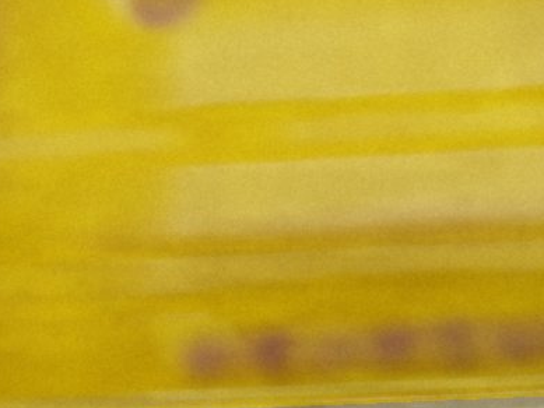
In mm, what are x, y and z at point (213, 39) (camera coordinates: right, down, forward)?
(-4, -11, 63)

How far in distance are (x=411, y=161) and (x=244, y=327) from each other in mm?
14

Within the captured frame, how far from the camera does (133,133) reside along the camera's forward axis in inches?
2.41

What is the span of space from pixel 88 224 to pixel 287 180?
0.013 meters

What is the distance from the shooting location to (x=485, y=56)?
0.198 feet

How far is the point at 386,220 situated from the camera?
5.6cm

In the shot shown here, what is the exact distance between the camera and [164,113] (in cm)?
6.2

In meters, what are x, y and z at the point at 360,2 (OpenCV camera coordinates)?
(0.006, -0.014, 0.063)

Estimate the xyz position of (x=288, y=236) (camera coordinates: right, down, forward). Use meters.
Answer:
(0.001, 0.002, 0.057)

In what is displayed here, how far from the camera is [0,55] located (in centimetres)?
6.5

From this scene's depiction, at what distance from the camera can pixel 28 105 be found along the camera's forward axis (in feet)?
0.207

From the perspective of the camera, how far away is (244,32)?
0.207 ft

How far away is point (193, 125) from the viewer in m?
0.061

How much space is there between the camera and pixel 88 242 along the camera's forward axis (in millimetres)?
58

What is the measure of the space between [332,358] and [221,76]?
2.0 centimetres
